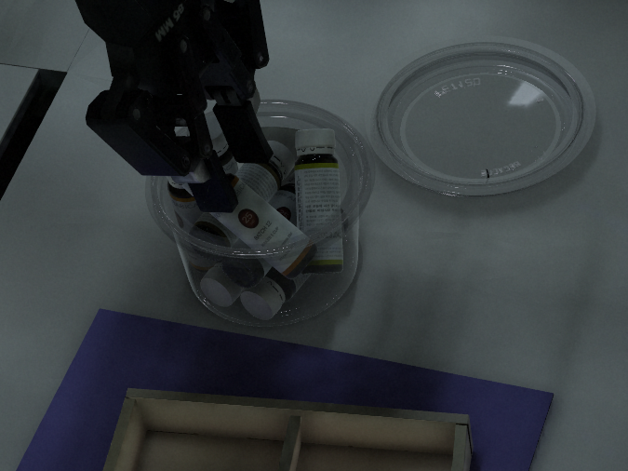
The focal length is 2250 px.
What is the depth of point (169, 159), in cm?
111.8
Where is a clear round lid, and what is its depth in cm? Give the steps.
Position in the image: (464, 128)
Edge pixels: (364, 117), (595, 117)
Span in the image = 595 - 364 = 231 px
True span: about 13.3 cm
Distance = focal length * true span / span in the image = 2250 * 13.3 / 231 = 129.5 cm
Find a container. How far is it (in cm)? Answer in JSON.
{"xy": [276, 270], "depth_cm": 118.9}
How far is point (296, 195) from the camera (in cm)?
122.5
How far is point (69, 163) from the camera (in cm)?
133.6
